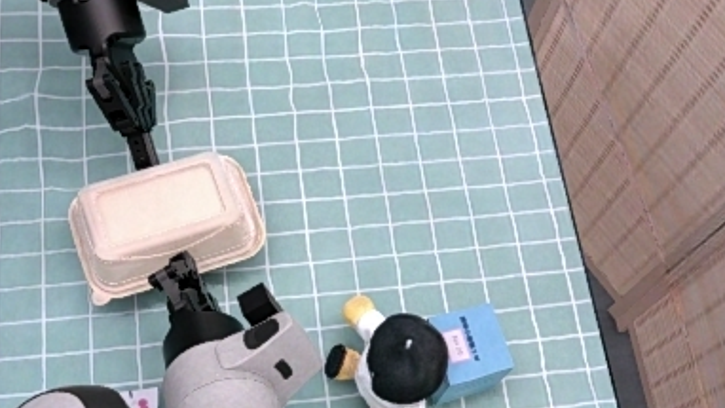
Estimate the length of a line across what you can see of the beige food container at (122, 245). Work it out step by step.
Real size ≈ 17.2 cm
Opposite edges: (82, 245), (246, 194)
Size in the image = √((246 − 82)² + (245 − 194)²) = 172 px
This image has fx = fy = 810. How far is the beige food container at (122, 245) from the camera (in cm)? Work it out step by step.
Distance = focal length × real size / size in the image = 810 × 17.2 / 172 = 81.0 cm
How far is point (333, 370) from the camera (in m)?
0.84
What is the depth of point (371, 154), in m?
0.96
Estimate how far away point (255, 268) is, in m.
0.90
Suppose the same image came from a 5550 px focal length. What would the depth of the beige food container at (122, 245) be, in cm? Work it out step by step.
Distance = focal length × real size / size in the image = 5550 × 17.2 / 172 = 555.0 cm
